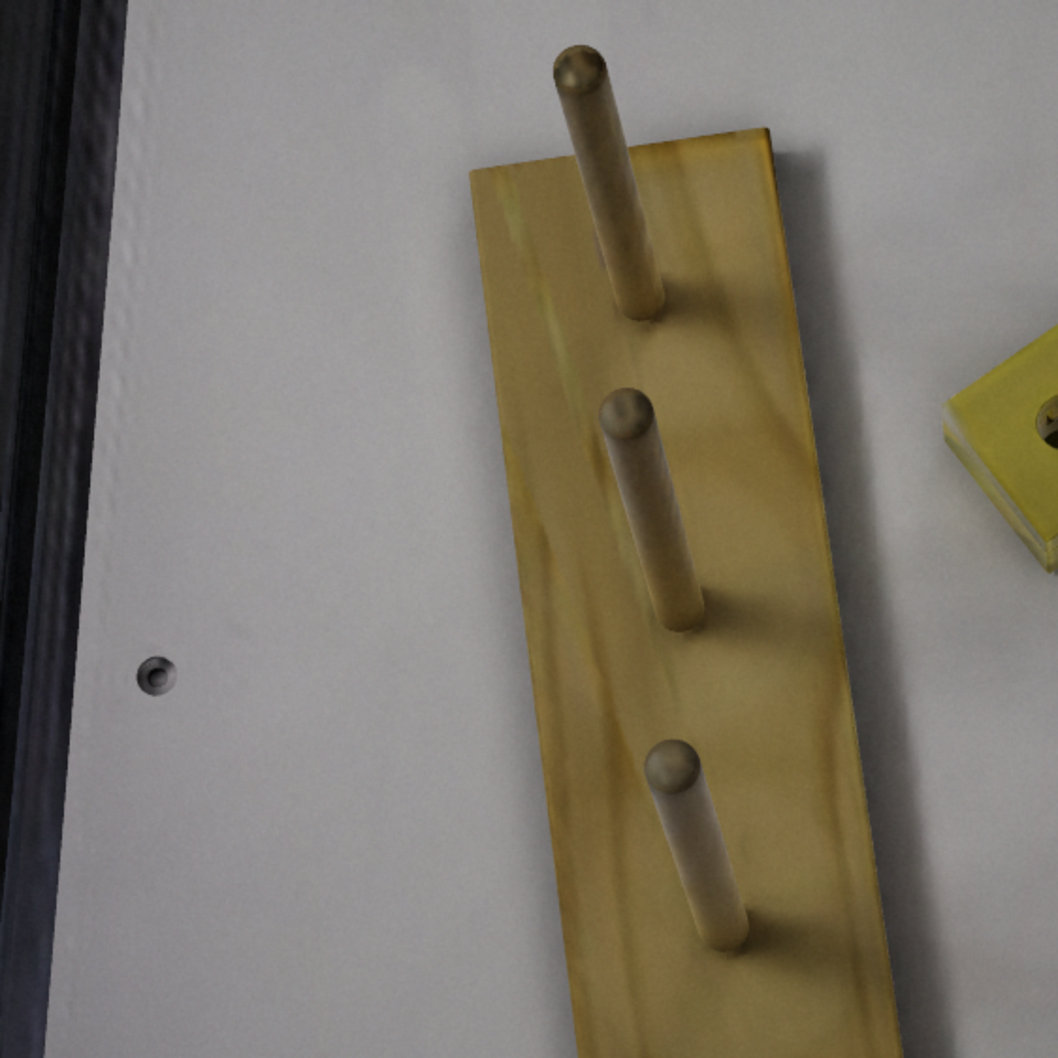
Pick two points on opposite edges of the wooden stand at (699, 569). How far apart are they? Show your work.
Real size: about 8.7 cm
Opposite edges: (519, 592), (829, 553)
Apparent size = sqrt((829 - 519)^2 + (592 - 553)^2) = 312 px
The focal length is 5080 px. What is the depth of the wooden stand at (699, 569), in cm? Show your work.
Distance = focal length * real size / apparent size = 5080 * 8.7 / 312 = 141.7 cm
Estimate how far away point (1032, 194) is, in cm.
145.4
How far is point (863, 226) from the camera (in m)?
1.455
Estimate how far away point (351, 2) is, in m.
1.487
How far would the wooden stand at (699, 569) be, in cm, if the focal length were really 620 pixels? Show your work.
Distance = focal length * real size / apparent size = 620 * 8.7 / 312 = 17.3 cm
